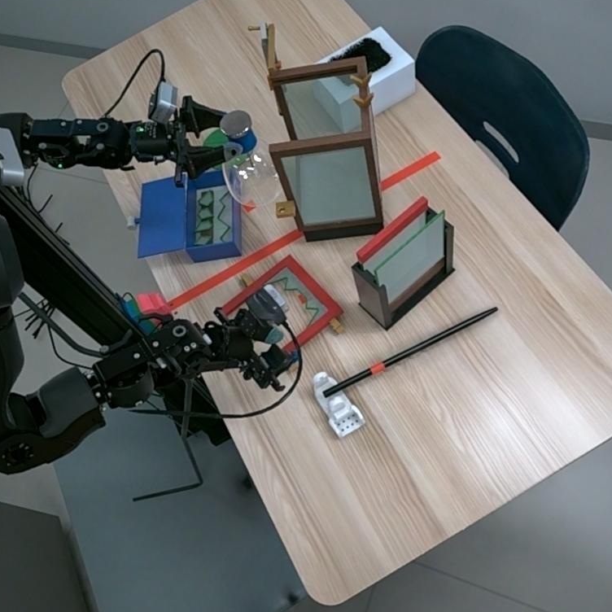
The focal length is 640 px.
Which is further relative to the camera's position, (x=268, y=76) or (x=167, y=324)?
(x=268, y=76)

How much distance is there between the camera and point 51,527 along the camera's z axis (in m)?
1.613

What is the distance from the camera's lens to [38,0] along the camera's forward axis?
228.9cm

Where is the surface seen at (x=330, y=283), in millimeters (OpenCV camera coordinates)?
(39, -37, 1055)

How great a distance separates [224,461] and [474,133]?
0.893 metres

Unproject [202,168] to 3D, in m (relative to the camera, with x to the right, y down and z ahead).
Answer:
(-0.154, -0.203, 0.950)

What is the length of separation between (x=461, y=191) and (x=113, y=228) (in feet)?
4.483

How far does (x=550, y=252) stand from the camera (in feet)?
3.297

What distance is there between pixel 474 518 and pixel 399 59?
2.531 feet

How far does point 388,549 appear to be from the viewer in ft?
2.841

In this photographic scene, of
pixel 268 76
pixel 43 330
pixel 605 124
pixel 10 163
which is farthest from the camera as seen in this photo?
pixel 43 330

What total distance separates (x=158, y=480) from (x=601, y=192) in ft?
4.700

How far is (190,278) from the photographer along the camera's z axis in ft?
3.645

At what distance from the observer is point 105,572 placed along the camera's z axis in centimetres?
141.9

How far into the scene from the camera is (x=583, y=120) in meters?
1.862

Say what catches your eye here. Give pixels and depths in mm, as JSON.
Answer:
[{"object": "showcase", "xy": [343, 191], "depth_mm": 963}, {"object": "black rod", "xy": [429, 342], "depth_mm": 959}, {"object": "rack", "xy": [369, 292], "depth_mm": 928}, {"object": "pane", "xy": [405, 262], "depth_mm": 906}]

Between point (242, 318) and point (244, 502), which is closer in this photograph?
point (242, 318)

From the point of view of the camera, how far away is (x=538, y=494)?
152.6cm
